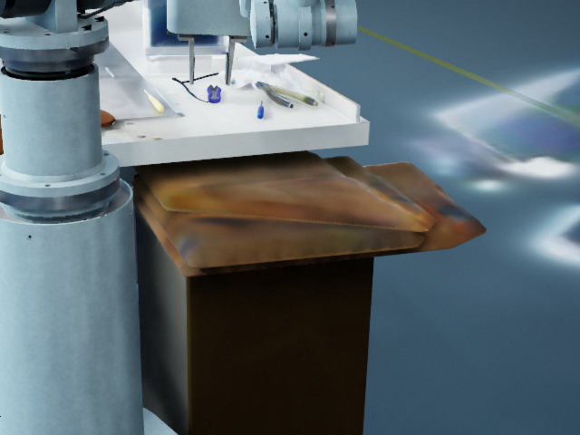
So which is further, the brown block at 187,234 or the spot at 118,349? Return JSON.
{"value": "brown block at 187,234"}

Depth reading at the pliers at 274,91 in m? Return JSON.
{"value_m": 1.87}

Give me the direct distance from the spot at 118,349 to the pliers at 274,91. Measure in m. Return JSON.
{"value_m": 0.85}

